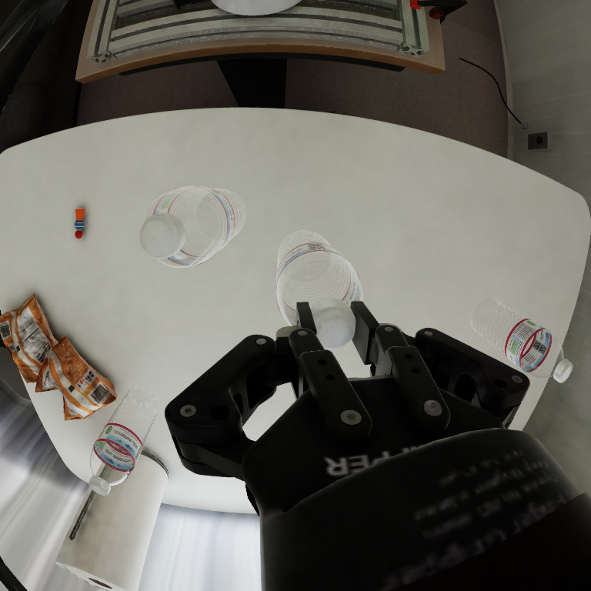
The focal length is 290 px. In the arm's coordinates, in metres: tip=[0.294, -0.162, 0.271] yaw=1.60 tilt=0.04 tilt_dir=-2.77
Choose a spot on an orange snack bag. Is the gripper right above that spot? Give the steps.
Orange snack bag: pixel (91, 394)
Spot straight below the gripper: (302, 257)
Gap right in the picture ≈ -0.343 m
Gap up in the picture ≈ -0.209 m
Picture right, in the arm's axes = (cos(yaw), sin(yaw)) = (cos(1.60), sin(1.60)) = (-0.029, 1.000)
Picture up, in the arm's axes = (-sin(yaw), cos(yaw)) = (-1.000, -0.029)
Move = gap right · picture right + gap up · picture up = -0.343 · (-0.029, 1.000) + (-0.209) · (-1.000, -0.029) = (0.219, -0.337) m
New position = tip + move = (0.294, -0.162) + (0.219, -0.337) = (0.513, -0.499) m
Length of the move = √(0.219² + (-0.337)²) = 0.402 m
Lined up (within 0.02 m)? 0.402 ≥ 0.02, so no
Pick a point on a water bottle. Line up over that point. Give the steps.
Water bottle: pixel (116, 445)
Spot straight below the gripper: (302, 257)
Gap right in the picture ≈ -0.244 m
Gap up in the picture ≈ -0.208 m
Picture right, in the arm's axes = (cos(yaw), sin(yaw)) = (cos(1.60), sin(1.60)) = (-0.029, 1.000)
Picture up, in the arm's axes = (-sin(yaw), cos(yaw)) = (-1.000, -0.029)
Move = gap right · picture right + gap up · picture up = -0.244 · (-0.029, 1.000) + (-0.208) · (-1.000, -0.029) = (0.215, -0.238) m
New position = tip + move = (0.294, -0.162) + (0.215, -0.238) = (0.509, -0.400) m
Length of the move = √(0.215² + (-0.238)²) = 0.321 m
Lined up to begin with (within 0.02 m)? 0.321 ≥ 0.02, so no
